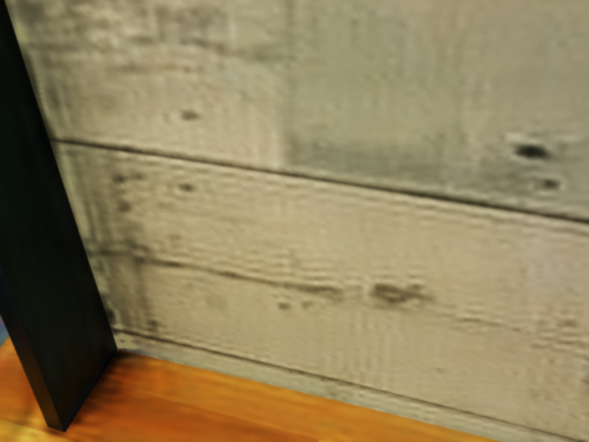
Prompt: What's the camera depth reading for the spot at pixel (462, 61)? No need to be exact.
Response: Around 16 cm.

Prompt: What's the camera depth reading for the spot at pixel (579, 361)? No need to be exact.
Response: Around 21 cm.

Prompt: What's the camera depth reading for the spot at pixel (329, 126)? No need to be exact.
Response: Around 18 cm.

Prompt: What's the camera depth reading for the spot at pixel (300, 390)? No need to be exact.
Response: Around 27 cm.

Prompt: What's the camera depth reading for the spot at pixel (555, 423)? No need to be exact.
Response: Around 23 cm.

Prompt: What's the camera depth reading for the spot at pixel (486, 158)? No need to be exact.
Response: Around 17 cm.

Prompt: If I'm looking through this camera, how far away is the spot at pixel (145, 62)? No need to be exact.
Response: Around 18 cm.

